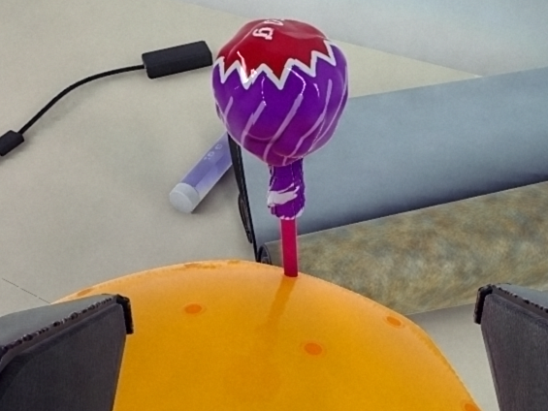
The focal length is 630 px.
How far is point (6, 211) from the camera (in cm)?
48.8
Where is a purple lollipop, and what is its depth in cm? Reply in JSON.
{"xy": [297, 74], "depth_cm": 11.3}
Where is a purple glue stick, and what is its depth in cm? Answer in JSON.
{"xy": [209, 164], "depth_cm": 48.6}
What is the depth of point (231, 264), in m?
0.17
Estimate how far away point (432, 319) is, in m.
0.41
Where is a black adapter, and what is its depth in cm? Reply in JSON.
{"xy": [176, 60], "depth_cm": 59.8}
